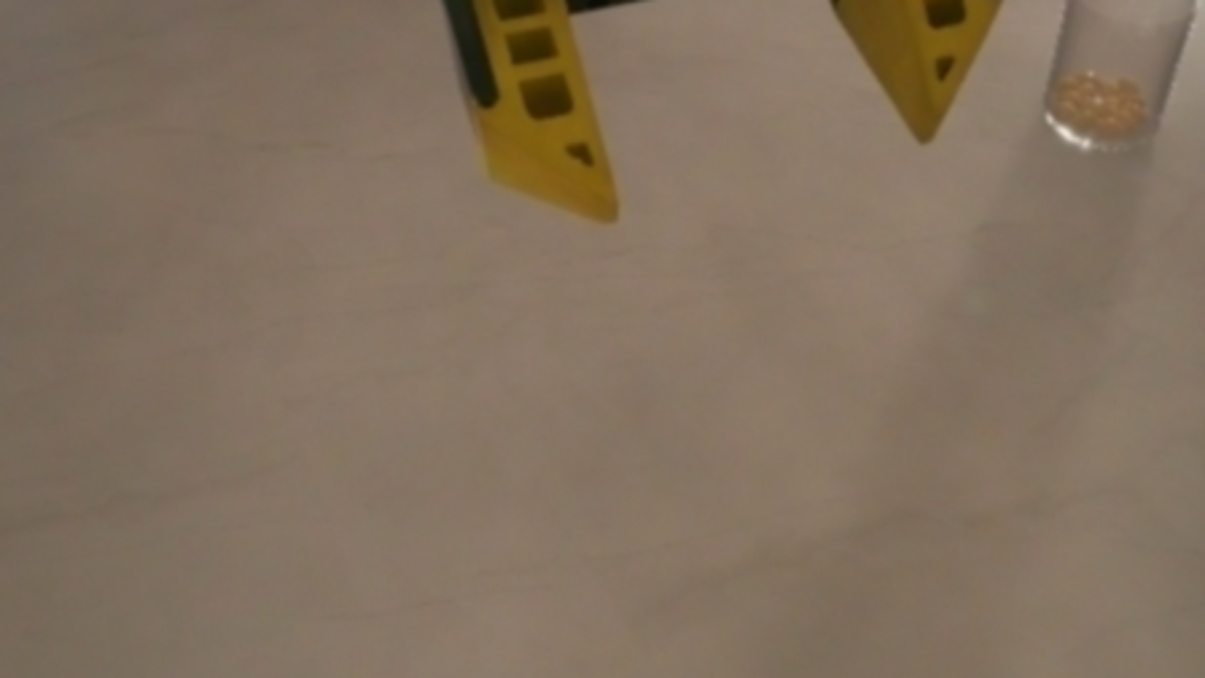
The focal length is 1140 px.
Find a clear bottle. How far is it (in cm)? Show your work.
Location: (1128, 95)
Edge pixels: (1057, 37), (1180, 66)
Size in pixels = sqrt((1180 - 1057)**2 + (66 - 37)**2) = 126 px
True size ~ 4.9 cm
Distance from the camera = focal length * true size / size in pixels = 1140 * 4.9 / 126 = 44.3 cm
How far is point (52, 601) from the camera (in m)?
0.306
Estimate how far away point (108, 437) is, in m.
0.349
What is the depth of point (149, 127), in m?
0.473
